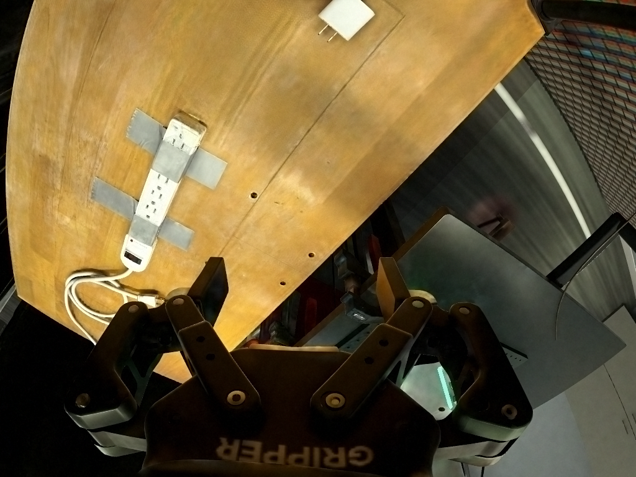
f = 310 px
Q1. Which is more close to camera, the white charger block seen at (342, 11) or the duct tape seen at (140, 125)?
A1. white charger block

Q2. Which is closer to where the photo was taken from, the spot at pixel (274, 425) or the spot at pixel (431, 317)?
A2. spot at pixel (274, 425)

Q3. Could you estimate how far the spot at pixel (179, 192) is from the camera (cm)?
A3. 41.6

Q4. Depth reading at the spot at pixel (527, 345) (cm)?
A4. 55.8

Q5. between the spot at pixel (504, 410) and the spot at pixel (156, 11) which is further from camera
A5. spot at pixel (156, 11)

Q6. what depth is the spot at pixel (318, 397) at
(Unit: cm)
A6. 7.4

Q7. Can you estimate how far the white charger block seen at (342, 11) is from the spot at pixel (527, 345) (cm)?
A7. 70.5

